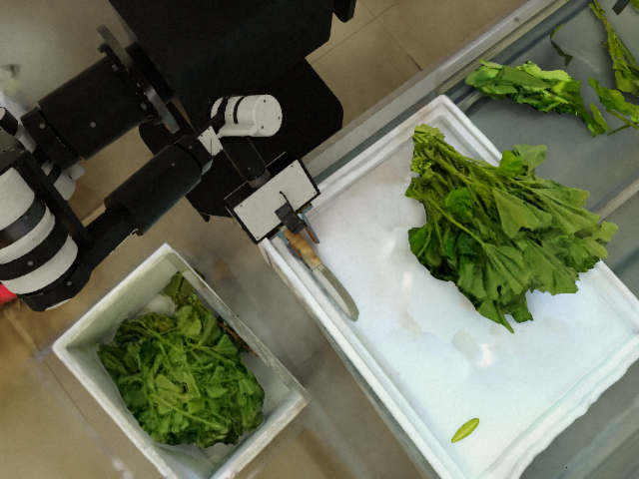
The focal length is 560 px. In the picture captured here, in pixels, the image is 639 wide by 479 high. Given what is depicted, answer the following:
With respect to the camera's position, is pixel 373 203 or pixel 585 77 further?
pixel 585 77

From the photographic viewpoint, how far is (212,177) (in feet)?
5.152

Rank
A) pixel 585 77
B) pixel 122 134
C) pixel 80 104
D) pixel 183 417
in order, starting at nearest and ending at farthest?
pixel 80 104 → pixel 122 134 → pixel 585 77 → pixel 183 417

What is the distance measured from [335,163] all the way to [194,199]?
601 millimetres

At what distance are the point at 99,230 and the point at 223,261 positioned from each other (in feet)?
3.893

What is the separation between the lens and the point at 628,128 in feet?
3.601

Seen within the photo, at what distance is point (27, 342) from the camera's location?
1776 millimetres

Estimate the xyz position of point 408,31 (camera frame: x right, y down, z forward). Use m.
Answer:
(0.323, -0.752, 2.004)

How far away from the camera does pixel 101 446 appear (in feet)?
5.697

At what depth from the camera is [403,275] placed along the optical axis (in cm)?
100.9

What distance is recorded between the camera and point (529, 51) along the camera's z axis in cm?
113.6

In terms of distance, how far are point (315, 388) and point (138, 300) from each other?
622mm

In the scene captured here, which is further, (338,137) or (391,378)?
(338,137)

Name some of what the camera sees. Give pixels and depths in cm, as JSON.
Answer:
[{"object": "knife", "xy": [340, 298], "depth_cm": 99.6}]

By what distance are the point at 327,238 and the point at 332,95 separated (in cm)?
72.8

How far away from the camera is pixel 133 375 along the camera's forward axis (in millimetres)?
1598

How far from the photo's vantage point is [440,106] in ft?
3.519

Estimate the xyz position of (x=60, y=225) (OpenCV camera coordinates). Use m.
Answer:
(-0.271, -0.015, 0.581)
